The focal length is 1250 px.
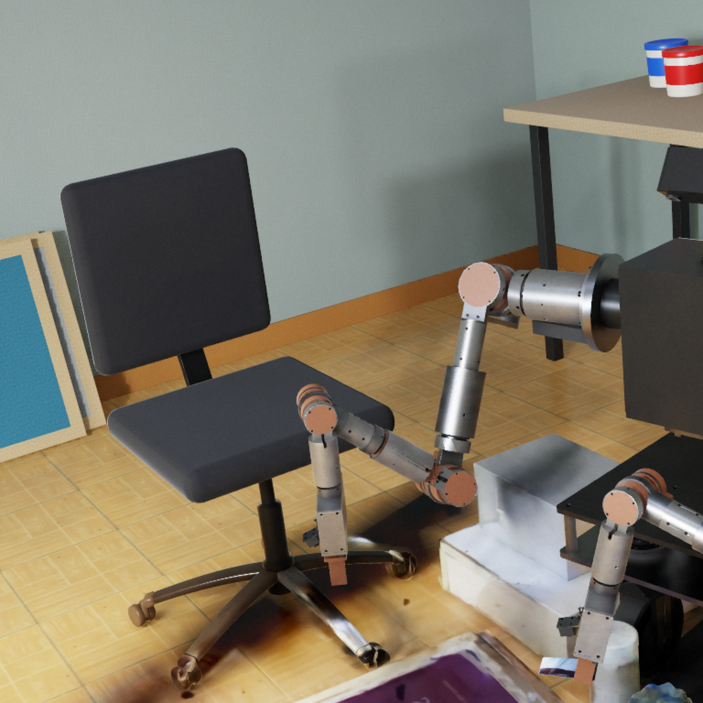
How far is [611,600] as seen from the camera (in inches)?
71.69

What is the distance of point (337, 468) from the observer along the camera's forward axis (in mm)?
2100

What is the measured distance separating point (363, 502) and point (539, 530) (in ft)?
2.478

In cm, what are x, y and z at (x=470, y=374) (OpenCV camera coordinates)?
(21.4, 4.2, 223.5)

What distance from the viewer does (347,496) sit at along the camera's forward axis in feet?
10.586

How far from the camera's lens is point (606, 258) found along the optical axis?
216.1 centimetres

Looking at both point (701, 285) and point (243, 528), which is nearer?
point (701, 285)

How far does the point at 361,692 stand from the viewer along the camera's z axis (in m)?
2.344

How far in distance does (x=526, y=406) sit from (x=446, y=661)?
1.340 metres

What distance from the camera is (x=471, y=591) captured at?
2.637 meters

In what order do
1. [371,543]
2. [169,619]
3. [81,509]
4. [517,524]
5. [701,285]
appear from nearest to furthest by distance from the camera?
1. [701,285]
2. [517,524]
3. [169,619]
4. [371,543]
5. [81,509]

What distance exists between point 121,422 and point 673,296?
3.842 ft

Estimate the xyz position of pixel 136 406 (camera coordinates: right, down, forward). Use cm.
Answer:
(-45.3, 11.7, 263.7)

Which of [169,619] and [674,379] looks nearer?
[674,379]

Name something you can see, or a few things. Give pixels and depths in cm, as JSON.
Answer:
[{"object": "card", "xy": [564, 666], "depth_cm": 192.4}, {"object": "dark swivel chair", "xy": [136, 264], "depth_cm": 262.2}]

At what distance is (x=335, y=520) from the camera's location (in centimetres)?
207.1

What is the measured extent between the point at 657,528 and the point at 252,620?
99.9cm

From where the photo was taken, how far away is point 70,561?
3.078m
